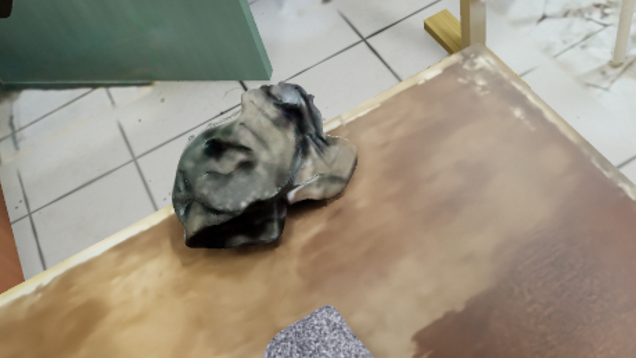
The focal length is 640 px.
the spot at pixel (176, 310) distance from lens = 0.455 meters
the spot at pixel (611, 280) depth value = 0.402 meters
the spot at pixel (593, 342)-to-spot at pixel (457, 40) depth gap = 1.068 meters
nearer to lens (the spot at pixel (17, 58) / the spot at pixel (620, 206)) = The spot at pixel (620, 206)
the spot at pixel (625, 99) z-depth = 1.303 meters
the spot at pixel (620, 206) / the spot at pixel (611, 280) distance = 0.057 meters
